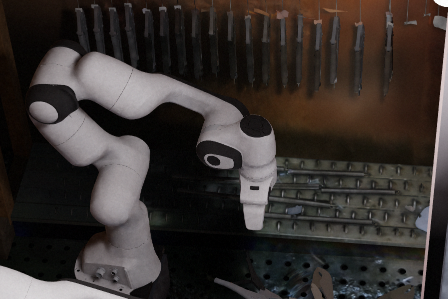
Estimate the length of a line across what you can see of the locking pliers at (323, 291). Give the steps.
Actual span: about 5.4 cm
Edges: (312, 293), (333, 290)
Apparent span = sqrt((333 - 312)^2 + (293 - 290)^2) = 21 px
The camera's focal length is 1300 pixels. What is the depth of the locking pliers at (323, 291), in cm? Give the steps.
Depth = focal length * actual span / apparent span = 1300 * 5.4 / 21 = 334.3 cm
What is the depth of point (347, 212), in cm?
354.7
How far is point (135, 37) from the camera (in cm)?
341.5
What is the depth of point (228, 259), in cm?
363.1
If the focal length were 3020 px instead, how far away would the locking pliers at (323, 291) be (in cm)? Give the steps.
Depth = focal length * actual span / apparent span = 3020 * 5.4 / 21 = 776.6 cm
